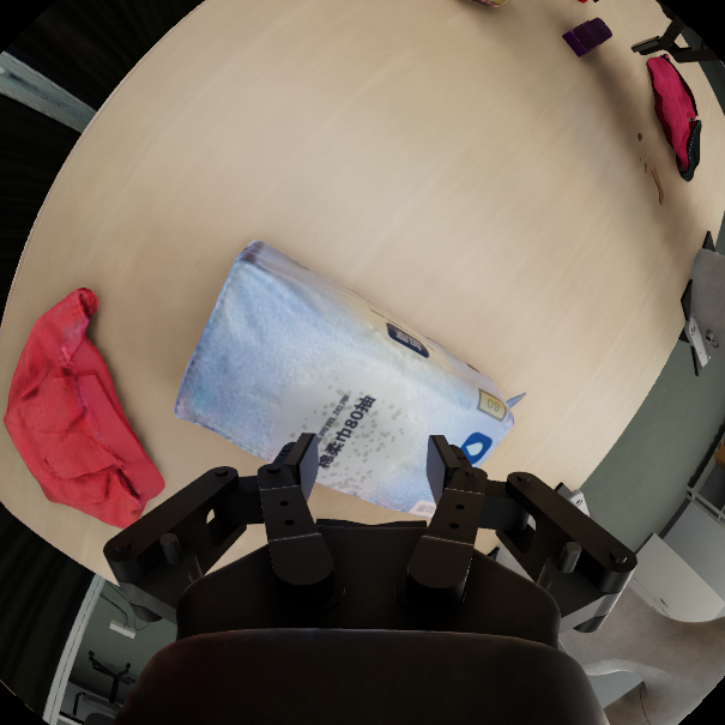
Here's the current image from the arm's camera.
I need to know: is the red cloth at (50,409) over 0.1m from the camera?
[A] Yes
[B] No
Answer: [A]
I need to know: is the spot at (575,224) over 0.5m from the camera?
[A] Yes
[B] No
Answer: [B]
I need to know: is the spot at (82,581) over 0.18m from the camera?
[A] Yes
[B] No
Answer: [A]
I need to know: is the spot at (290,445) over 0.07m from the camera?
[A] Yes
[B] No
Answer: [A]
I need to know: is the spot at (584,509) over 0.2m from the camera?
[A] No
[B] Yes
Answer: [B]
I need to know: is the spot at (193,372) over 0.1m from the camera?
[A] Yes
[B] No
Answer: [A]
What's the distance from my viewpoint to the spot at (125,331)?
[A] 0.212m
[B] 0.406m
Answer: [A]
